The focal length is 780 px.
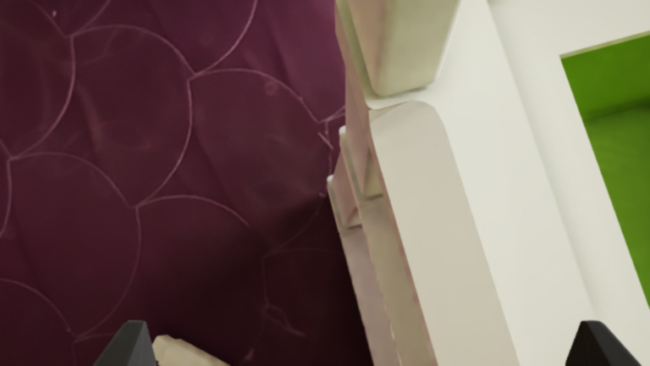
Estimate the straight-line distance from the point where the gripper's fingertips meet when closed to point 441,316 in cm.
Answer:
10.5

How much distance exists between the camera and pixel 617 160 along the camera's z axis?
42.1 cm

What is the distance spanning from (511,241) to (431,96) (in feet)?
0.162

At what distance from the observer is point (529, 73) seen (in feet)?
0.821

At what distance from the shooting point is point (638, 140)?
423 millimetres

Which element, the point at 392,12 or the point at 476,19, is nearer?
the point at 392,12

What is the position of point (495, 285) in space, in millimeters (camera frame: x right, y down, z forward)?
(48, 29, 222)

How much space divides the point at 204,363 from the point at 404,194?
39.2 centimetres

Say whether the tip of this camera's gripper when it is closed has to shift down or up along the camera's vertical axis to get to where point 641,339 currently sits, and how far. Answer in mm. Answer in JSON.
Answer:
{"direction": "down", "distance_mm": 20}

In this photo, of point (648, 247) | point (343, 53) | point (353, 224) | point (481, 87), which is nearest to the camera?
point (481, 87)

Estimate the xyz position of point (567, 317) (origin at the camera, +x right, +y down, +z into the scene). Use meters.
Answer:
(0.068, 0.037, 0.219)

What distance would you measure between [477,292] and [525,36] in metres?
0.086

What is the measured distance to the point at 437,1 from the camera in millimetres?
175

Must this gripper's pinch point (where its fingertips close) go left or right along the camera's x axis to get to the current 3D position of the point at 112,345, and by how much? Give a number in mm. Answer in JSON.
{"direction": "left", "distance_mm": 38}

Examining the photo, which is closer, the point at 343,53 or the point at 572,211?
the point at 572,211

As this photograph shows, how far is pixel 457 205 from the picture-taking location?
0.229m

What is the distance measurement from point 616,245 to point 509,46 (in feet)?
0.233

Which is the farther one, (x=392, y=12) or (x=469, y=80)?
(x=469, y=80)

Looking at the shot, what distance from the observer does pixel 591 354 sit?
12.1 cm

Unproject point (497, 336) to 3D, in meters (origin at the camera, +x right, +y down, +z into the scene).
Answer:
(0.048, 0.043, 0.220)

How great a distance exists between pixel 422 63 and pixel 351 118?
0.425 ft

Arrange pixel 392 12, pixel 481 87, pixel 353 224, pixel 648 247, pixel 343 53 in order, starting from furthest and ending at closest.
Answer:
pixel 353 224 > pixel 648 247 > pixel 343 53 > pixel 481 87 > pixel 392 12

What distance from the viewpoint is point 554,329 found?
0.218 m

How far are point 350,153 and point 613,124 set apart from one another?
144 millimetres

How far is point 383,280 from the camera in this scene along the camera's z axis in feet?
1.356

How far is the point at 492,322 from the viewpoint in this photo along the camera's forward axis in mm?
221

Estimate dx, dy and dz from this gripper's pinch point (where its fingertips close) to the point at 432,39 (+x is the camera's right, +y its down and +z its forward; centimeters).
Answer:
(2.1, -6.2, 6.7)
